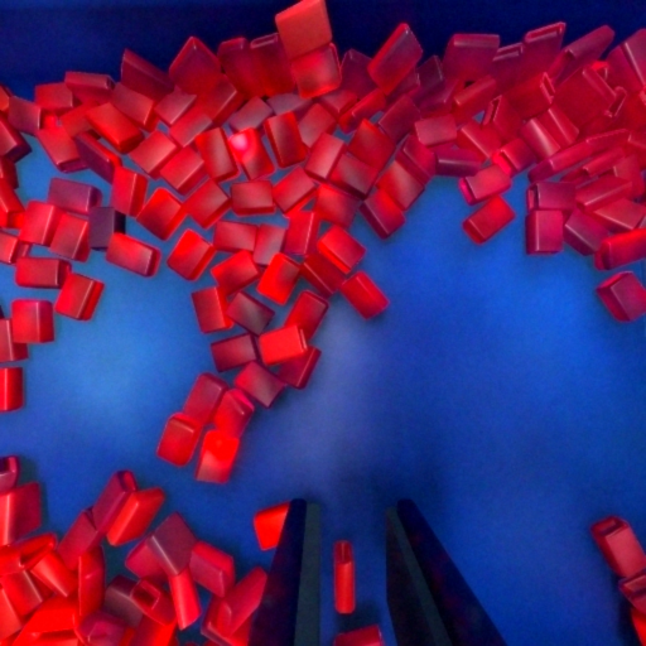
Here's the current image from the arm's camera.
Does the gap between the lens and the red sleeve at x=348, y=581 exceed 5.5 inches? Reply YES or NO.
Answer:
NO.
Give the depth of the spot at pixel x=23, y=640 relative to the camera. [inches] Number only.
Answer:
2.4
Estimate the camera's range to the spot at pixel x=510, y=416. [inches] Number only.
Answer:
2.8
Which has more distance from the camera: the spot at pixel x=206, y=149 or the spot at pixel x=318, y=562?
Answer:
spot at pixel x=206, y=149
